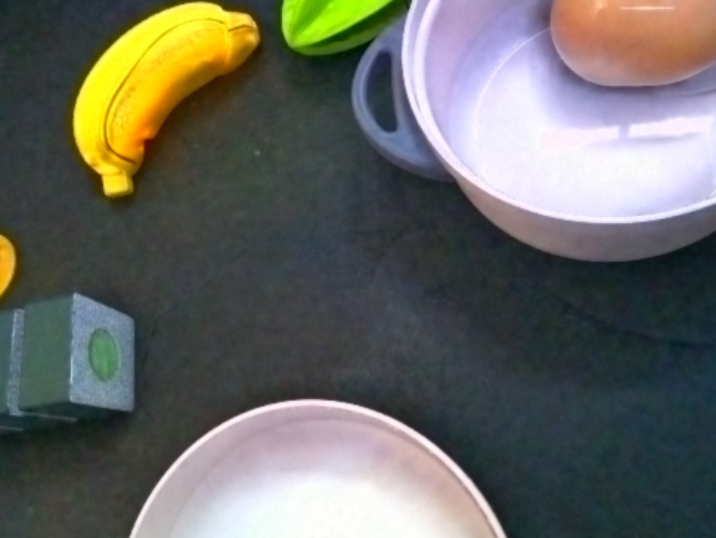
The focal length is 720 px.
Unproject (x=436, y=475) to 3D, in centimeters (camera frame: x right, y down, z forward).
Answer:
(2.3, 6.1, 21.7)

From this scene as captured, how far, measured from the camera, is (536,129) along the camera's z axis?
0.25 metres

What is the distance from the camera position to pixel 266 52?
0.30m

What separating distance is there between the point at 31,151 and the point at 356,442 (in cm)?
20.1

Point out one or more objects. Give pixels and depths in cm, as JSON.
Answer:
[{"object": "smooth oval toy", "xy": [638, 22], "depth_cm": 21.1}, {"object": "yellow banana toy", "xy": [164, 43], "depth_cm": 27.3}]

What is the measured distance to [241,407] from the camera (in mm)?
255

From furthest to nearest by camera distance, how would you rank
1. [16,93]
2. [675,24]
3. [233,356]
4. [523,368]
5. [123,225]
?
[16,93] > [123,225] > [233,356] > [523,368] > [675,24]

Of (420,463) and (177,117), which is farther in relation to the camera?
(177,117)

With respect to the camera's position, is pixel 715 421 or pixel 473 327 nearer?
pixel 715 421

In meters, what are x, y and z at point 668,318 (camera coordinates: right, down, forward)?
(0.096, 0.015, 0.225)

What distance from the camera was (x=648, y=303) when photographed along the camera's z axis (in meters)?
0.23

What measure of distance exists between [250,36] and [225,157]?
0.162ft

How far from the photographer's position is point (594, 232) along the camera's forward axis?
0.19 meters

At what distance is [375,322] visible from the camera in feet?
0.82

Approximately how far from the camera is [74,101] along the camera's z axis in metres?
0.32

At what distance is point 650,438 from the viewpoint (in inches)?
8.53

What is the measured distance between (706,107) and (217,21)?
0.592 ft

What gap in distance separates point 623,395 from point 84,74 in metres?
0.26
